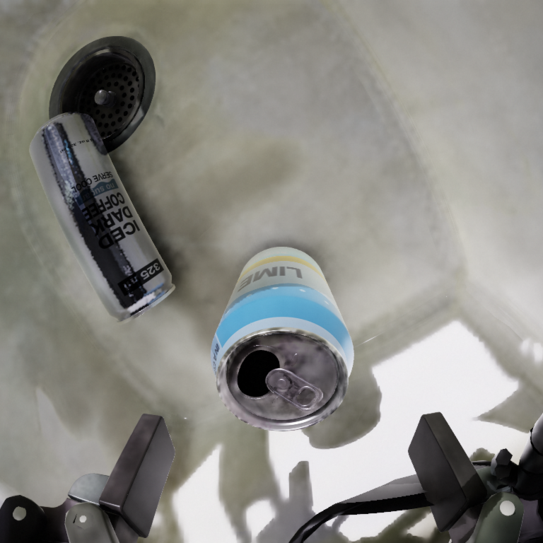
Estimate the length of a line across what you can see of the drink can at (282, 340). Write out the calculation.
Actual size ≈ 6.0 cm
Endpoints: (222, 315), (351, 369)
Size in the image = √((351 - 222)² + (369 - 315)²) = 140 px
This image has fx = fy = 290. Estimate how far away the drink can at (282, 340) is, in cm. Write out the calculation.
Distance from the camera = focal length × actual size / size in the image = 290 × 6.0 / 140 = 12.4 cm
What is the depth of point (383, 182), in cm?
20.4
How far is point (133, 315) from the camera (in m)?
0.178
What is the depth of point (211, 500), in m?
0.168
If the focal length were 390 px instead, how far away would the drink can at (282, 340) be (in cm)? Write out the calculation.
Distance from the camera = focal length × actual size / size in the image = 390 × 6.0 / 140 = 16.7 cm
